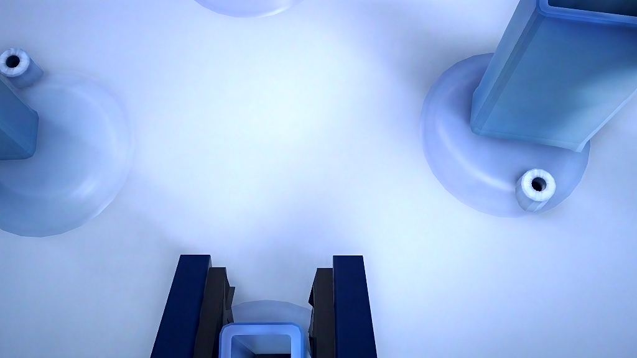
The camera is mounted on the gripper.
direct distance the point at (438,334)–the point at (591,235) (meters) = 0.03
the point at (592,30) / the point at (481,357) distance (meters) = 0.06
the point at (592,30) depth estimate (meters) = 0.09
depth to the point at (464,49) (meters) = 0.13
